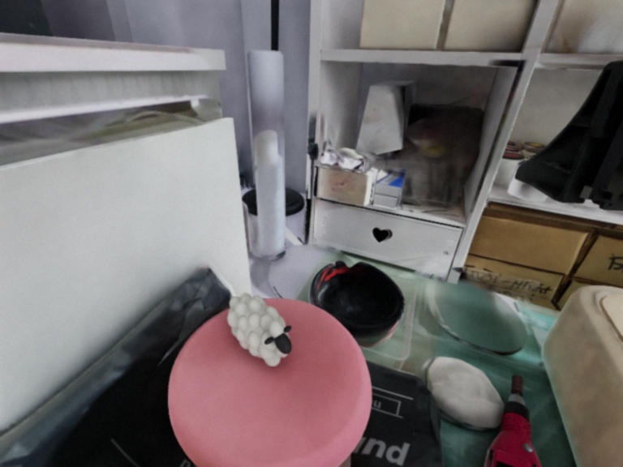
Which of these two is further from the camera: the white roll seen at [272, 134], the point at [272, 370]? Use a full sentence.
Measured from the camera, the farther of the white roll seen at [272, 134] and the point at [272, 370] is the white roll seen at [272, 134].
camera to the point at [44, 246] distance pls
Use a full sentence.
The point at [44, 246] sits 0.132 m from the camera.
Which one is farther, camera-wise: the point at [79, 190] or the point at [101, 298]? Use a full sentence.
Comparing how far the point at [79, 190] and the point at [101, 298] are from the camera, the farther is the point at [101, 298].
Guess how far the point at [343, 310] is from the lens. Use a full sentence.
The range from the camera to the point at [343, 310] is 0.333 m.
